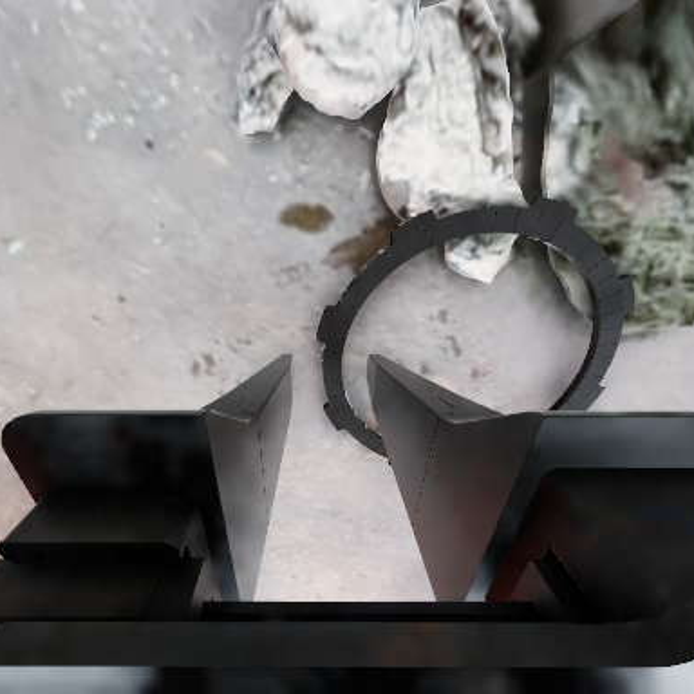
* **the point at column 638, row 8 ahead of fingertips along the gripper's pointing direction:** 1 cm.
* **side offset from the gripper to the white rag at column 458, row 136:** 4 cm right.
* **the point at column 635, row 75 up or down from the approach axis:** Up.
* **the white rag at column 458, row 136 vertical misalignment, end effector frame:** 8 cm up.
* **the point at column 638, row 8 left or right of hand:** Right.
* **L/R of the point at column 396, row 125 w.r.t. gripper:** Right.
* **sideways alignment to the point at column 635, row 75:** 9 cm right.
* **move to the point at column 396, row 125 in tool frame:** 2 cm right, 8 cm up, 1 cm forward.
